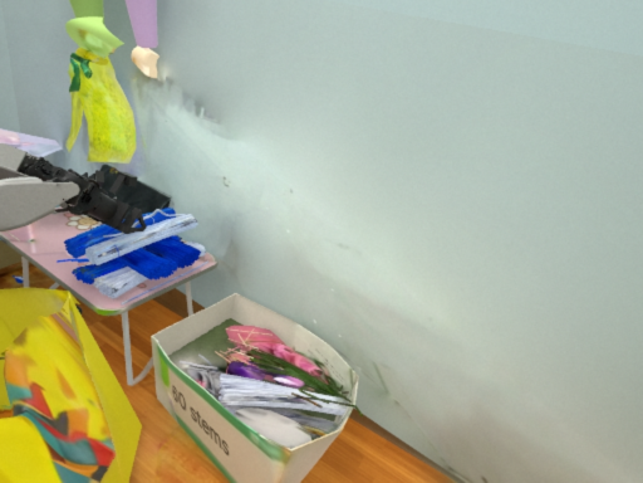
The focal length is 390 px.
How far is the purple wrapped bouquet seen at (142, 22) away from the yellow mesh bouquet seen at (116, 138) (centimetres)? Tell me briefly.
roughly 39 centimeters
What's the distance to the yellow mesh bouquet seen at (116, 138) from the camera position (centimetres)? Tell me briefly.
The yellow mesh bouquet seen at (116, 138) sits about 129 centimeters away.
In the actual world, point (63, 337) is how far from point (79, 189) (centimetres)? Tell me briefly.
I get 34 centimeters.
Which one is more in the foreground, point (63, 337) or the purple wrapped bouquet seen at (142, 22)? Tell me briefly.
Point (63, 337), I think.
